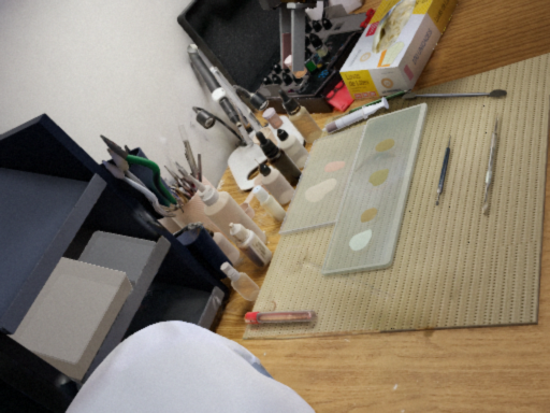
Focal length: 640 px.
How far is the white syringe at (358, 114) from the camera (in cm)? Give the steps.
Real size ≈ 10.4 cm
Endpoints: (326, 130), (386, 102)
Size in pixels = √((386 - 326)² + (130 - 102)²) = 66 px
Depth = focal length × real size / size in pixels = 640 × 10.4 / 66 = 100.8 cm
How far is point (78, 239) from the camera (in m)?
0.848
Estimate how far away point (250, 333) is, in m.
0.816
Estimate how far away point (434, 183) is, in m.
0.801
